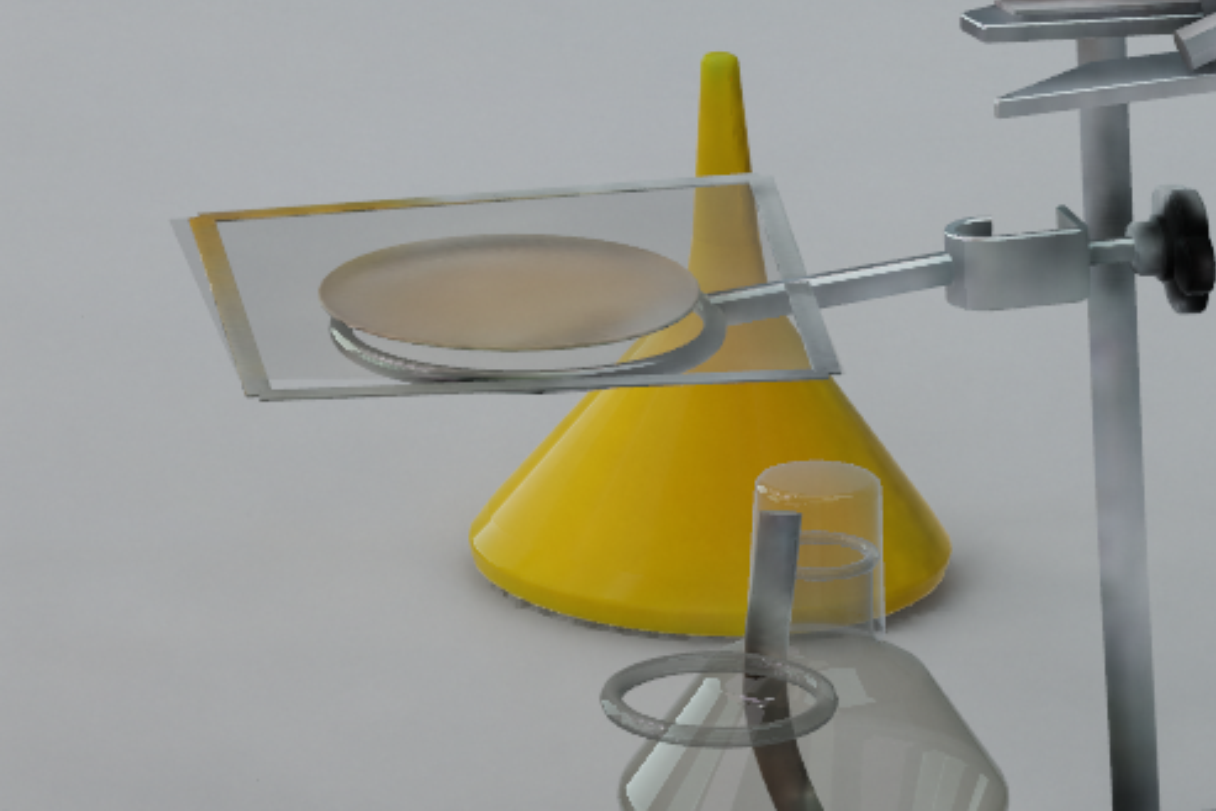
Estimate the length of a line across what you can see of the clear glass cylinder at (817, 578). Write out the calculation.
Real span ≈ 3.9 cm
Edge pixels: (814, 461), (819, 655)
Apparent span = √((819 − 814)² + (655 − 461)²) = 194 px
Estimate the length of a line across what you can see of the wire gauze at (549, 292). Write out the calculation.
Real span ≈ 11.5 cm
Edge pixels: (212, 317), (806, 274)
Apparent span = √((806 − 212)² + (317 − 274)²) = 596 px
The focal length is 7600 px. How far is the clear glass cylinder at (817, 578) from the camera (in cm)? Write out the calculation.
Depth = focal length × real span / apparent span = 7600 × 3.9 / 194 = 152.8 cm
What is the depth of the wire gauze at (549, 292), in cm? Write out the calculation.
Depth = focal length × real span / apparent span = 7600 × 11.5 / 596 = 146.6 cm
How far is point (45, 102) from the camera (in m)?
2.137
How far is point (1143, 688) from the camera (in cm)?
151.5
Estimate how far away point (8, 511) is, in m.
1.803
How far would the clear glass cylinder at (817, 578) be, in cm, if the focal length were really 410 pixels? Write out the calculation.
Depth = focal length × real span / apparent span = 410 × 3.9 / 194 = 8.2 cm
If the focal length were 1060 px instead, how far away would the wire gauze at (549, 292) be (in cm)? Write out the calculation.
Depth = focal length × real span / apparent span = 1060 × 11.5 / 596 = 20.5 cm
